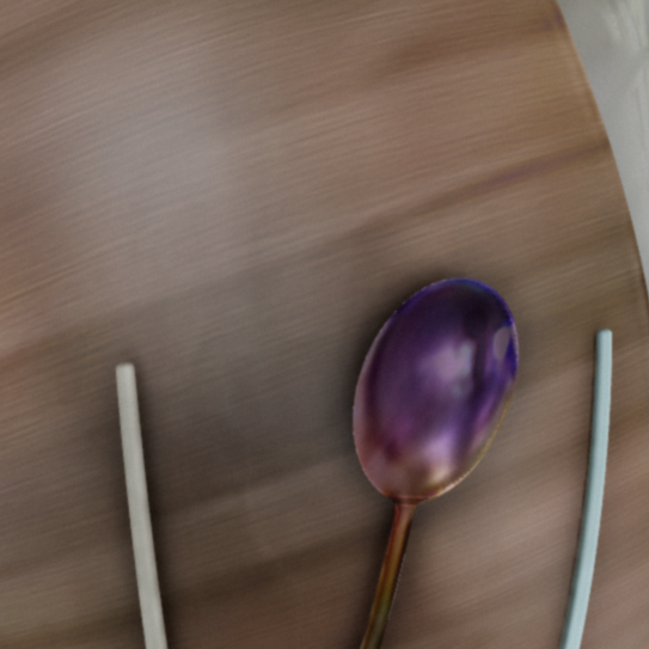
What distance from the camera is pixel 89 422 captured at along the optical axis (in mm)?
137

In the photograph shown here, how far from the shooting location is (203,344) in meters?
0.140

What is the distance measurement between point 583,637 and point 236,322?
0.498ft

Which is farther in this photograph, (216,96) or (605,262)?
(605,262)

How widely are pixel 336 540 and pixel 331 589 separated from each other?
0.015 m

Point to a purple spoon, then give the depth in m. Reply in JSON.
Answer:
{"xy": [432, 428], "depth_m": 0.149}

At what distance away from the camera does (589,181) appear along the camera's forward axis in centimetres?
15.3

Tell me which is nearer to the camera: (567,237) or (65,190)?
(65,190)

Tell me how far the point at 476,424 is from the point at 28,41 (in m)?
0.149

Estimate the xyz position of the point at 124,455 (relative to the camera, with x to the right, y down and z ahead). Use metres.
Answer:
(-0.047, 0.031, 0.135)

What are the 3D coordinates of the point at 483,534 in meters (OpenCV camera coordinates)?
(0.046, 0.057, 0.157)

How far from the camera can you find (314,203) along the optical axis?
5.56 inches

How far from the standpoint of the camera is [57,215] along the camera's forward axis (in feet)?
0.432

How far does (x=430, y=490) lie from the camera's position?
0.149m

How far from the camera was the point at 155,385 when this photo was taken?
0.139 meters

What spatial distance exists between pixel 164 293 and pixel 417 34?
92mm

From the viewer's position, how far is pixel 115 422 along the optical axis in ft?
0.454
